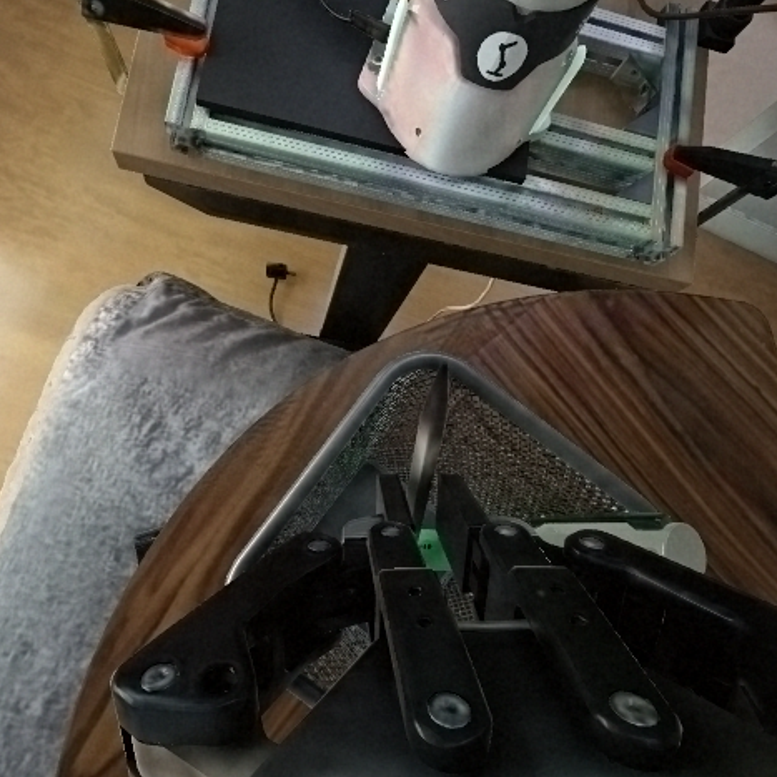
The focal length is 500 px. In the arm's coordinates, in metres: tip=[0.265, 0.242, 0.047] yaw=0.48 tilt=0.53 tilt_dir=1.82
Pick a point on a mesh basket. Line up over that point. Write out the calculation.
Mesh basket: at (350, 488)
Where the gripper would land: (413, 501)
Offset right in the picture ≈ -0.011 m
Offset up in the picture ≈ 0.010 m
Picture right, in the arm's axes = (cos(yaw), sin(yaw)) = (cos(0.48), sin(0.48)) = (0.887, 0.462)
Picture up, in the arm's axes = (-sin(yaw), cos(yaw)) = (-0.462, 0.887)
Move = offset right · picture right + offset up · picture up = -0.011 · (0.887, 0.462) + 0.010 · (-0.462, 0.887) = (-0.014, 0.004) m
New position = tip + move = (0.265, 0.242) + (-0.014, 0.004) = (0.251, 0.246) m
Length of the move = √((-0.014)² + 0.004²) = 0.015 m
Lined up before moving (within 0.02 m)? 0.015 < 0.02, so yes
